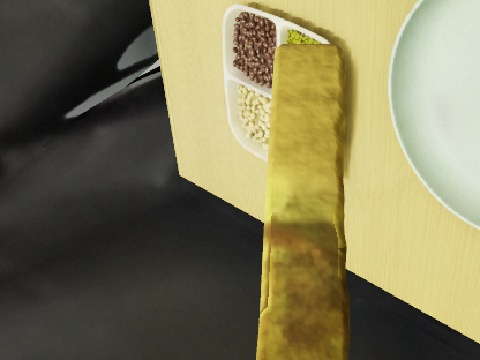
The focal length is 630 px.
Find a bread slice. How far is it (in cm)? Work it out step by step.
Pixel: (301, 305)
Endpoints: (260, 296), (349, 296)
Span in the image = 349 - 260 = 89 px
True span ~ 1.8 cm
Distance = focal length * true span / span in the image = 630 * 1.8 / 89 = 12.7 cm
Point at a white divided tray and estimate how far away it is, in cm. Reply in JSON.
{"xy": [233, 121], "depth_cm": 68.9}
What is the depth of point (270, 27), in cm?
59.0
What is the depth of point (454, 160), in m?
0.521
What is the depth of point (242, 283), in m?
0.813
